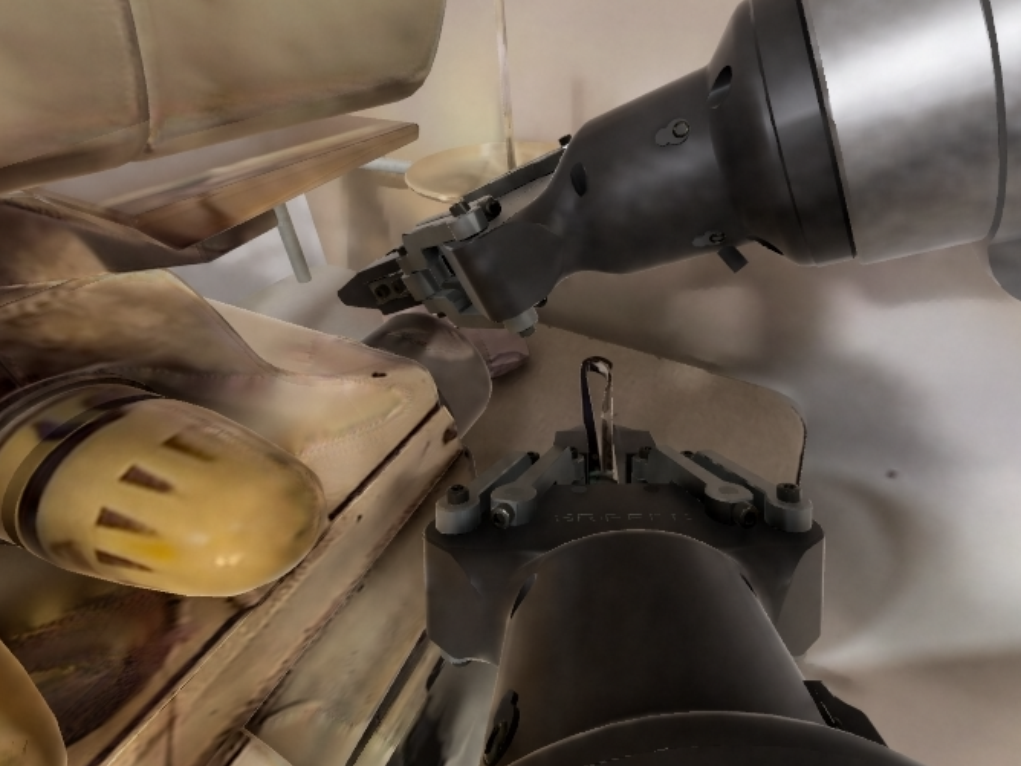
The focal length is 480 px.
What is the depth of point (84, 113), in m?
0.038
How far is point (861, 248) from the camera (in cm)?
10.8
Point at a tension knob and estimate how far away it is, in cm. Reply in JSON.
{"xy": [95, 509], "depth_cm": 5.0}
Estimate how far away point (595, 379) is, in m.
0.318
